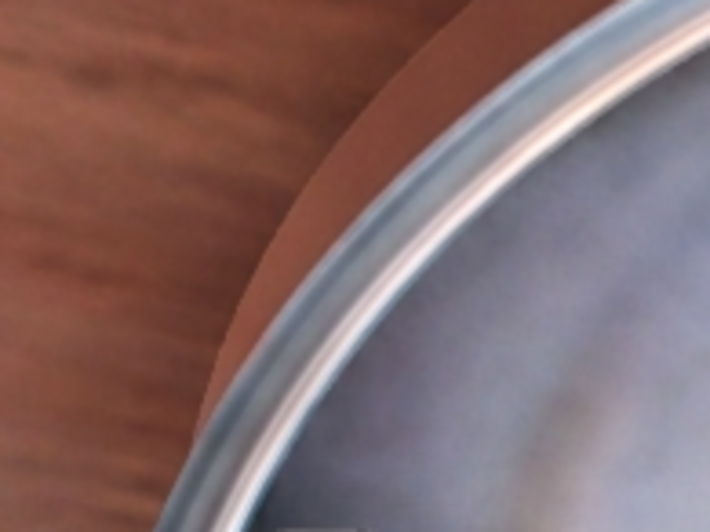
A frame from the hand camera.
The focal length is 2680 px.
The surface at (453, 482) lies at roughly 14.4 cm from the camera.
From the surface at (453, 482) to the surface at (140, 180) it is 3.5 cm.
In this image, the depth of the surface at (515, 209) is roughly 13.8 cm.
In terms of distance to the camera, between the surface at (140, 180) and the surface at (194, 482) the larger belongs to the surface at (140, 180).
